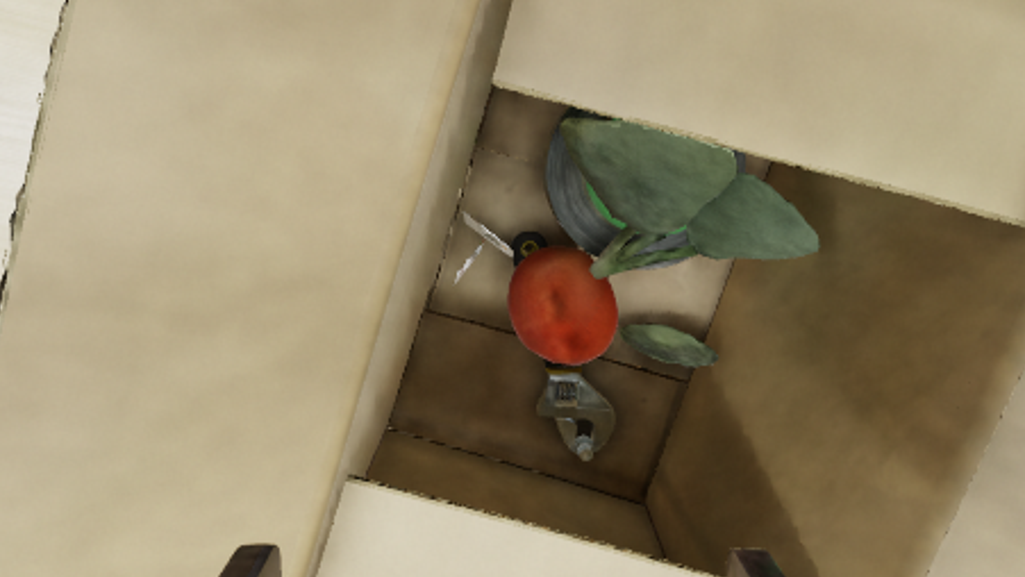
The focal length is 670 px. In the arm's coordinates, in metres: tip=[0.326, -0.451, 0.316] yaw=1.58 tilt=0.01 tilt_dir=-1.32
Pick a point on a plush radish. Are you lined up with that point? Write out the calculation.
Plush radish: pixel (551, 296)
Going straight down, the gripper lands at: (501, 270)
Gap right in the picture ≈ 0.029 m
Gap up in the picture ≈ 0.001 m
Picture right, in the arm's axes = (cos(yaw), sin(yaw)) = (cos(1.58), sin(1.58)) = (-0.009, 1.000)
Picture up, in the arm's axes = (-sin(yaw), cos(yaw)) = (-1.000, -0.009)
Move = gap right × picture right + gap up × picture up = 0.029 × (-0.009, 1.000) + 0.001 × (-1.000, -0.009) = (-0.001, 0.029) m
New position = tip + move = (0.326, -0.451) + (-0.001, 0.029) = (0.325, -0.422) m
Distance to move = √((-0.001)² + 0.029²) = 0.029 m
Lined up (within 0.02 m)? 0.029 ≥ 0.02, so no
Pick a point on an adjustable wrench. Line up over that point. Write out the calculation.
Adjustable wrench: pixel (576, 407)
Going straight down, the gripper lands at: (501, 270)
Gap right in the picture ≈ 0.053 m
Gap up in the picture ≈ -0.096 m
Picture right, in the arm's axes = (cos(yaw), sin(yaw)) = (cos(1.58), sin(1.58)) = (-0.009, 1.000)
Picture up, in the arm's axes = (-sin(yaw), cos(yaw)) = (-1.000, -0.009)
Move = gap right × picture right + gap up × picture up = 0.053 × (-0.009, 1.000) + (-0.096) × (-1.000, -0.009) = (0.096, 0.054) m
New position = tip + move = (0.326, -0.451) + (0.096, 0.054) = (0.422, -0.397) m
Distance to move = √(0.096² + 0.054²) = 0.110 m
Lined up before the move (within 0.02 m)? 0.110 ≥ 0.02, so no
